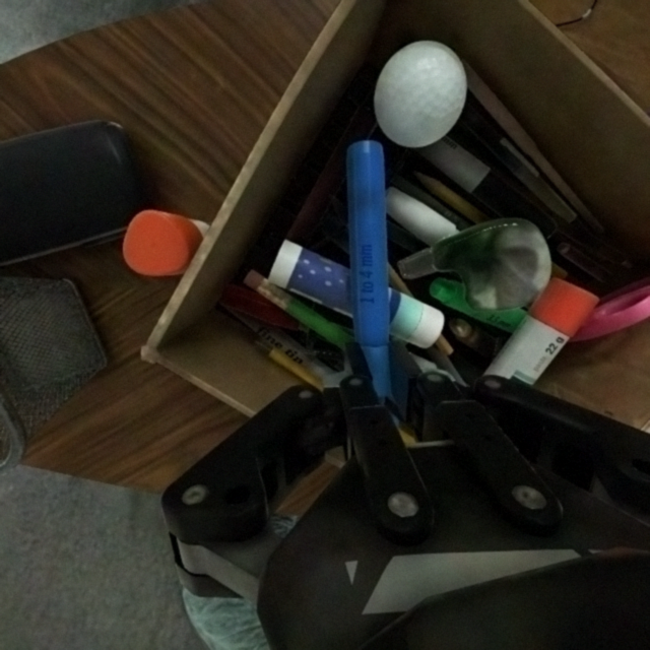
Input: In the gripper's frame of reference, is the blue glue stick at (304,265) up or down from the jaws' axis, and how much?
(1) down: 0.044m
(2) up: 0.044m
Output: 2
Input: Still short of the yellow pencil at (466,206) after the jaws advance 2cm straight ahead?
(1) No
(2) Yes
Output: 2
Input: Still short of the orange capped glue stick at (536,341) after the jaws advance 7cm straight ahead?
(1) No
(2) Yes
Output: 1
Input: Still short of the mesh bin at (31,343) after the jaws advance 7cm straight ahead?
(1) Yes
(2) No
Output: 1
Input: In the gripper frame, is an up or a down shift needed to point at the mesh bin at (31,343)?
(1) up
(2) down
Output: 2
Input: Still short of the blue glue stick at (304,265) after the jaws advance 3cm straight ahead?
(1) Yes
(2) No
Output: 2
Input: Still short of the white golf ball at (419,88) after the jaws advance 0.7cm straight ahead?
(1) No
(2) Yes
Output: 2
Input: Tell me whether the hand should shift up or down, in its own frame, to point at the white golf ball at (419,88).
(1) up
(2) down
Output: 1
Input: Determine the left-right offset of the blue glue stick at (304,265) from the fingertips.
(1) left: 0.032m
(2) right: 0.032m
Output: 1
